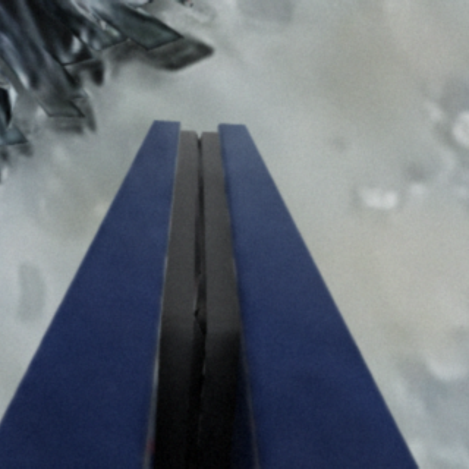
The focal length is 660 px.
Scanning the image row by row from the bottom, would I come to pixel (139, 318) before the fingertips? Yes
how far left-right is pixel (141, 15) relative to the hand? Left 12 millimetres
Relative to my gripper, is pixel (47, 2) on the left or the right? Left
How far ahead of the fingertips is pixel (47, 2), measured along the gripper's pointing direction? 73 millimetres
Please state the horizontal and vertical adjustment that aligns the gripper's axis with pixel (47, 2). Left 34 millimetres; up 24 millimetres
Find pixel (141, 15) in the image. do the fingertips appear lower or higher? Lower
